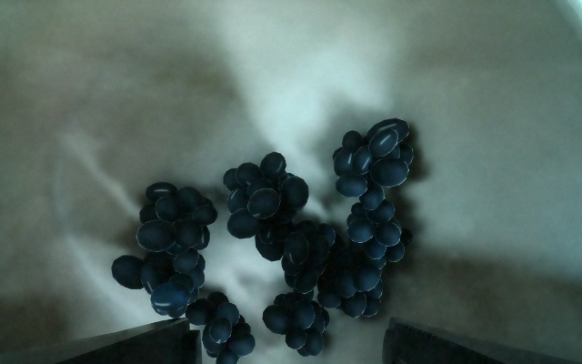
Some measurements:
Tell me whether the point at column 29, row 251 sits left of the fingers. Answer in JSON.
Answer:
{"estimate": true}
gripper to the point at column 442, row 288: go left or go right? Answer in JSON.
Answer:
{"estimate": "right"}
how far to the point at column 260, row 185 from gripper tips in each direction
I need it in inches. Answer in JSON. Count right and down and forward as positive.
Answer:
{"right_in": -0.4, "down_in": -1.8, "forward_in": 0.3}
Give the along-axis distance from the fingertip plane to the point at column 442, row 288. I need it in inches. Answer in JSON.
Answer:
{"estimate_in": 0.7}
